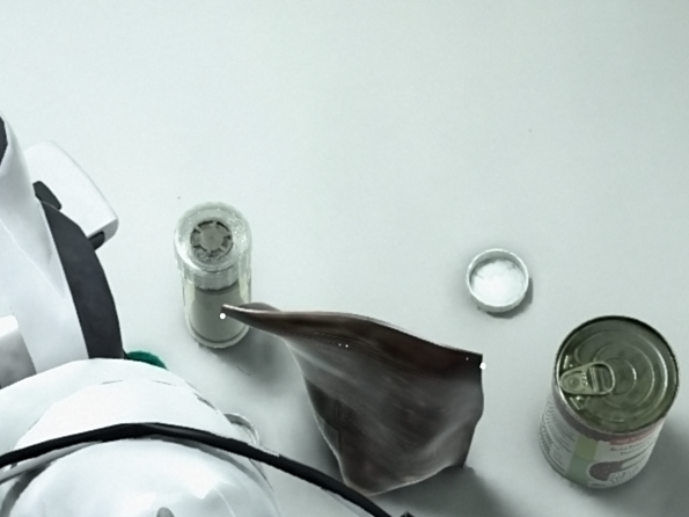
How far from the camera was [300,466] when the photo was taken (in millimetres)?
992

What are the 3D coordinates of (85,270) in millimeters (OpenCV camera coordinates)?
(-128, 6, 1292)

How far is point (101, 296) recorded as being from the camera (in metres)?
1.29

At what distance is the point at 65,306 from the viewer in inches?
50.05

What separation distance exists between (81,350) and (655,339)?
0.44 meters

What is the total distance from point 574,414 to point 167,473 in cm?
62.0

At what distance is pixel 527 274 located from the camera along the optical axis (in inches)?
66.86

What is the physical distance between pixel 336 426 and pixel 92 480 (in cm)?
64.5

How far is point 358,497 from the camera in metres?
0.99

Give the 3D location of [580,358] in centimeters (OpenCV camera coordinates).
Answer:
(14.1, 6.0, 157.7)

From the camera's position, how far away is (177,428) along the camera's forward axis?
99.0cm

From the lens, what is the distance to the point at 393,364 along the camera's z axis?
1.50m

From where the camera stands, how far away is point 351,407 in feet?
5.25

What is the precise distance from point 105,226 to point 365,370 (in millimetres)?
191

